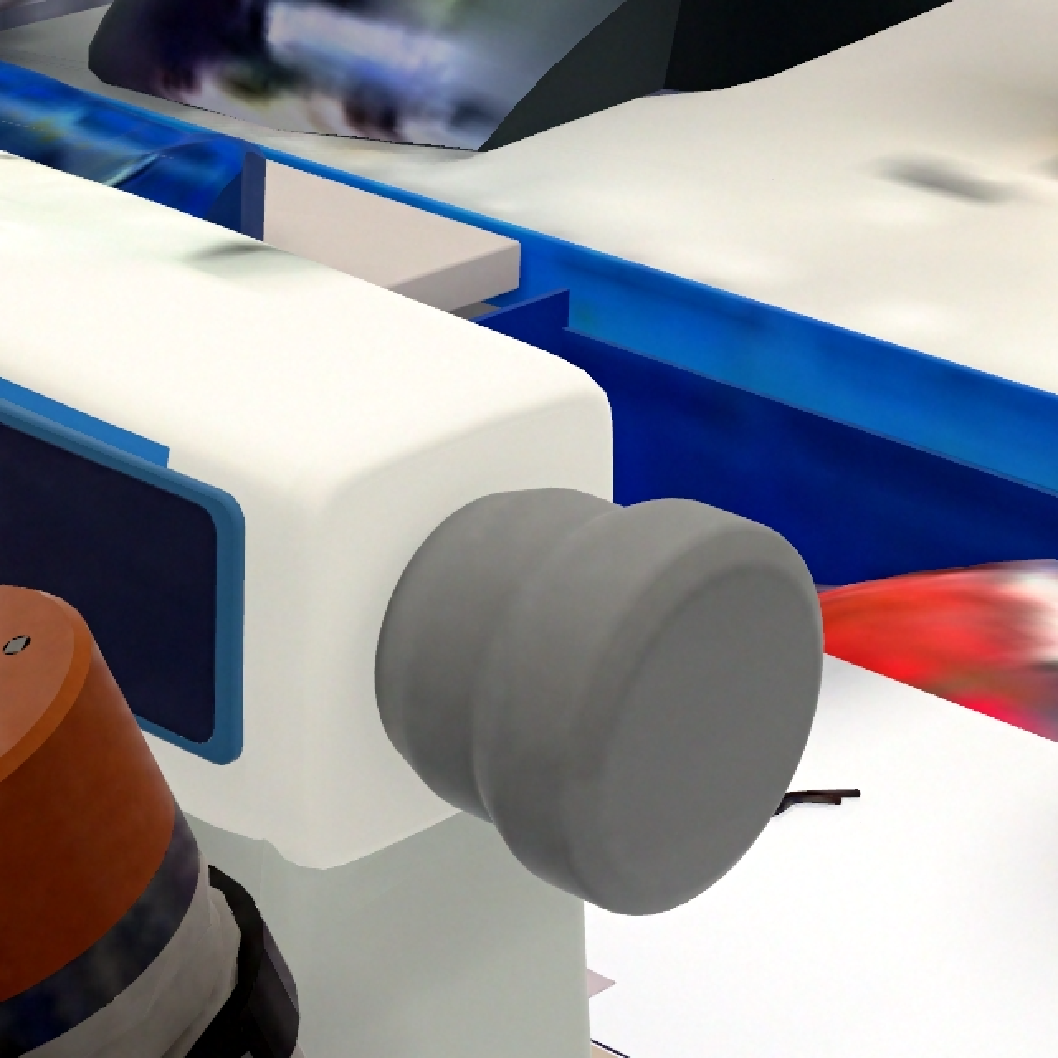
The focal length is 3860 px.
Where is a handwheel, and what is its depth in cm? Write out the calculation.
Location: (642, 693)
Edges: (394, 588), (796, 767)
Apparent size = √((796 − 394)² + (767 − 588)²) = 440 px
Physical size ≈ 10.0 cm
Depth = focal length × physical size ÷ apparent size = 3860 × 10.0 ÷ 440 = 87.7 cm
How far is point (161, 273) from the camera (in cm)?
94.0
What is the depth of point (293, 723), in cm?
86.1
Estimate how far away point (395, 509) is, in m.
0.861
